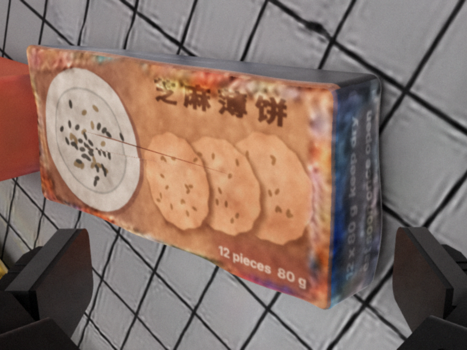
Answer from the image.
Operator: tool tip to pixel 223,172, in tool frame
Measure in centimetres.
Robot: left 0.9, up 0.0, forward 7.8
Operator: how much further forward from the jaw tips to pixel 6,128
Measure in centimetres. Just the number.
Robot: 19.2
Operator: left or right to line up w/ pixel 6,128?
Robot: left
